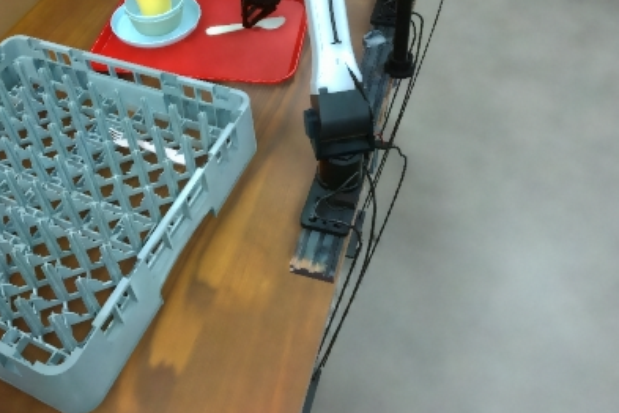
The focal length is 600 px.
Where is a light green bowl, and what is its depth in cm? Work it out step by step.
Pixel: (169, 27)
Opposite edges: (133, 27), (182, 15)
Apparent span = sqrt((182 - 133)^2 + (27 - 15)^2) = 50 px
True span ≈ 10.0 cm
Depth = focal length * true span / apparent span = 600 * 10.0 / 50 = 120.0 cm
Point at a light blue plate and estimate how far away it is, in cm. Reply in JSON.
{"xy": [123, 24], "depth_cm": 126.2}
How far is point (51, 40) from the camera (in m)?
1.262
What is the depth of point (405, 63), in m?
1.034
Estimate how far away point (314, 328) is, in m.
0.761
